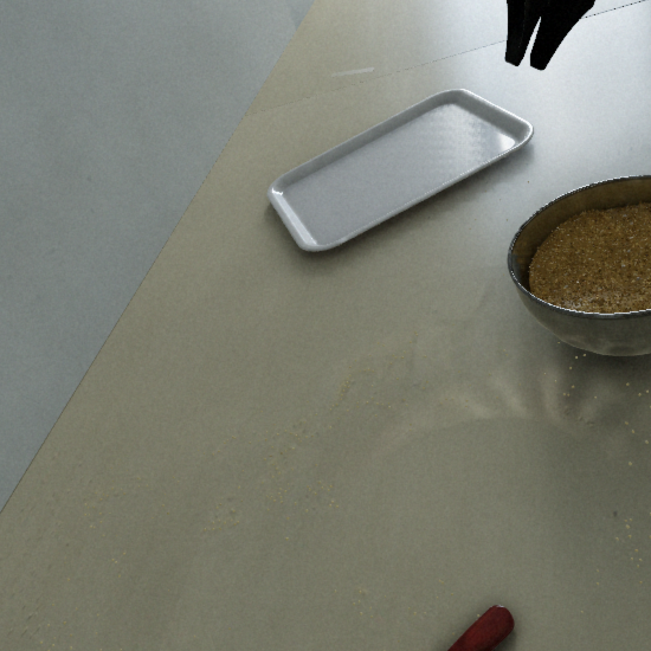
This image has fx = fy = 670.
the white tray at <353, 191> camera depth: 28 inches
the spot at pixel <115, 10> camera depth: 31 inches
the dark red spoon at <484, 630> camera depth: 13 inches
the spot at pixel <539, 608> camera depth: 13 inches
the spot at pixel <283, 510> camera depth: 18 inches
